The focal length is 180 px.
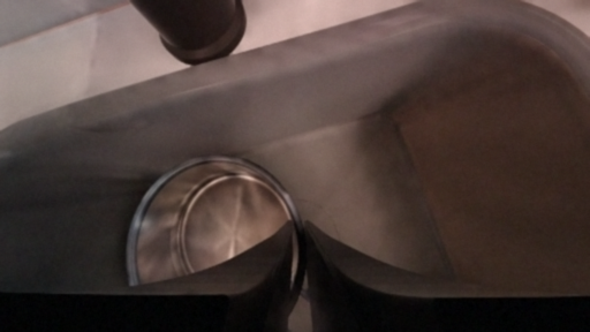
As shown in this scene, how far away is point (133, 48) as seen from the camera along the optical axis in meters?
0.080

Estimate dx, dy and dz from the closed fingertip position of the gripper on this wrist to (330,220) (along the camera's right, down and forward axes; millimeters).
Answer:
(22, 1, 13)

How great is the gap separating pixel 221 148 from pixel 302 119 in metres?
0.057

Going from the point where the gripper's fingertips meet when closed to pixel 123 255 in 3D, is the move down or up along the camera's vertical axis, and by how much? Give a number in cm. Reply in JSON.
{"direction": "down", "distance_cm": 1.9}

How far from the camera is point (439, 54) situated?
7.3 centimetres

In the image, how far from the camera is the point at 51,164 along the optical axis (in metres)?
0.085

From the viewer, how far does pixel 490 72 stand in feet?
0.230

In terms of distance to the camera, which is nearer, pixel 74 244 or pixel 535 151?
pixel 535 151

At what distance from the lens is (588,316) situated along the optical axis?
0.017m

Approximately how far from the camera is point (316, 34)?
6.5 cm

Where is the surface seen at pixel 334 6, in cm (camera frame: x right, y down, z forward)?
(1.6, -6.4, 7.2)

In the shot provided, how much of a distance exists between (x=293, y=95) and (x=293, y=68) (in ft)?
0.050

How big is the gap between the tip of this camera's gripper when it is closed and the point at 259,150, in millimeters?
60

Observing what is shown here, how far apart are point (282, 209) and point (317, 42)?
0.092m

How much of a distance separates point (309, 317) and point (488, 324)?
0.118 m

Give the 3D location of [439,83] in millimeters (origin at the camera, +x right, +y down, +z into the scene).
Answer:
(69, -40, 86)

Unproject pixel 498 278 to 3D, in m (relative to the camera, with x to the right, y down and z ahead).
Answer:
(0.097, 0.053, 0.085)

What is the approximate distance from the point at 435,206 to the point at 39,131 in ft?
0.639

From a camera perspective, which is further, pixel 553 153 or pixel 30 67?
pixel 30 67

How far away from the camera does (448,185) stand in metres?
0.099

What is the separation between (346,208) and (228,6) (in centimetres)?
11.7

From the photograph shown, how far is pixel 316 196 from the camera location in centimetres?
12.3

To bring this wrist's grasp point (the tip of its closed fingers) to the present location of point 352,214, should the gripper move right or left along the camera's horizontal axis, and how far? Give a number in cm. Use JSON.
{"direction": "right", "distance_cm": 3.6}

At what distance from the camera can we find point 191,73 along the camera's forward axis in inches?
2.66

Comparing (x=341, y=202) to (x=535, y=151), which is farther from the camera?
(x=341, y=202)
